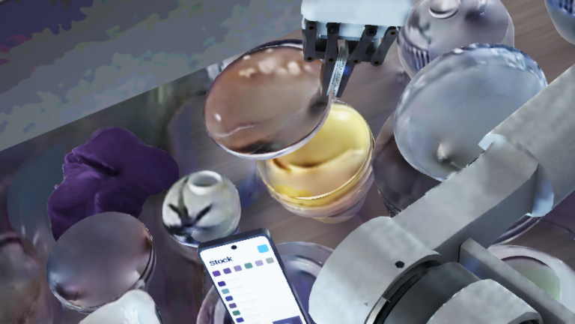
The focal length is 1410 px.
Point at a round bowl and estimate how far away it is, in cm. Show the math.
Pixel: (88, 274)
Edge pixels: (47, 281), (153, 240)
Size in pixels = √((153 − 47)² + (281 − 240)²) = 114 px
True size ≈ 13.5 cm
Depth = focal length × true size / size in pixels = 1410 × 13.5 / 114 = 167.0 cm
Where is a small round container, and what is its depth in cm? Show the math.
Pixel: (212, 201)
Edge pixels: (163, 222), (238, 194)
Size in pixels = √((238 − 163)² + (222 − 194)²) = 80 px
True size ≈ 9.4 cm
Depth = focal length × true size / size in pixels = 1410 × 9.4 / 80 = 165.7 cm
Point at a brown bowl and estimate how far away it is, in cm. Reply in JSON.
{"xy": [260, 106], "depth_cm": 140.2}
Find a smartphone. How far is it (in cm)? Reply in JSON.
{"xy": [262, 270], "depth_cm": 139.2}
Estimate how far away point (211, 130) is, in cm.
137.6
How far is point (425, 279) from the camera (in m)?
0.751
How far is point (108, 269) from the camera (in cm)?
167.0
